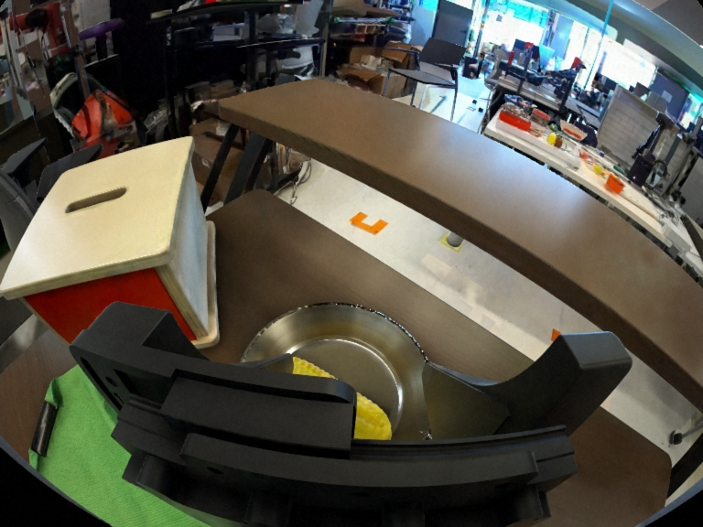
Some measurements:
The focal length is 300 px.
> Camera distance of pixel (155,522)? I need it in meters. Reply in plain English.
From the viewpoint of this photo, pixel (155,522) is 0.116 metres away.
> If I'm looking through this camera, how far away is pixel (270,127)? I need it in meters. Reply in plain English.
The camera's distance to pixel (270,127) comes out to 0.213 metres.
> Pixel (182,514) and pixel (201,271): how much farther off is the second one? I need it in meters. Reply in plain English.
The difference in camera distance, pixel (201,271) minus pixel (182,514), is 0.108 metres.
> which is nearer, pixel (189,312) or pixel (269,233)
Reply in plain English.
Weighing pixel (189,312) against pixel (269,233) for camera distance, the nearer is pixel (189,312).
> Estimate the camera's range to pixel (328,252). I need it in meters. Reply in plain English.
The picture puts pixel (328,252) at a depth of 0.301 metres.
